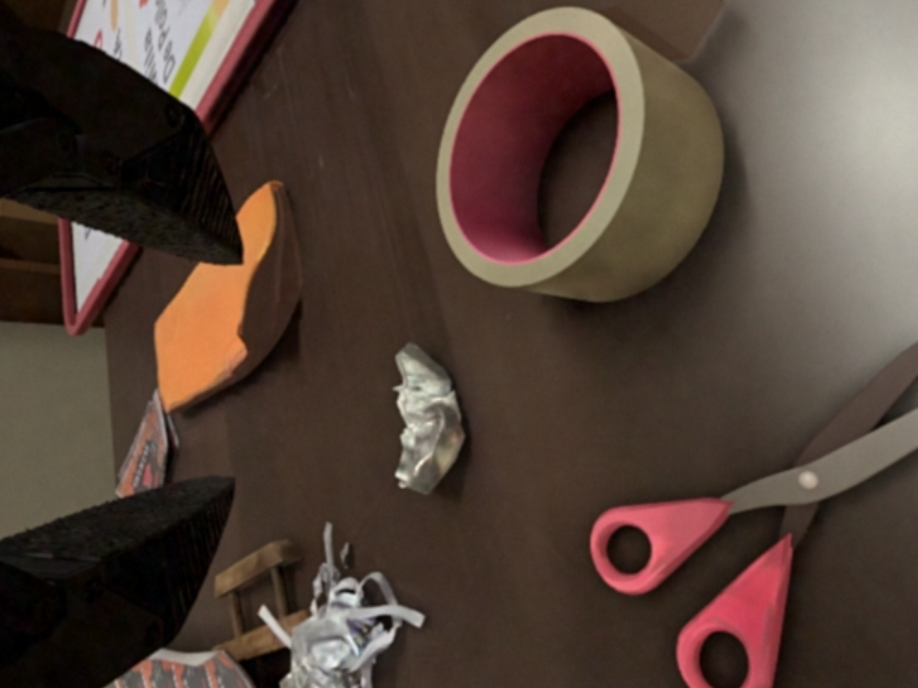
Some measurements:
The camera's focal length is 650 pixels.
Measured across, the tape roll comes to 4.6in.
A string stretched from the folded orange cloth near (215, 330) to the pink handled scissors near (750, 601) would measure 16.6in.
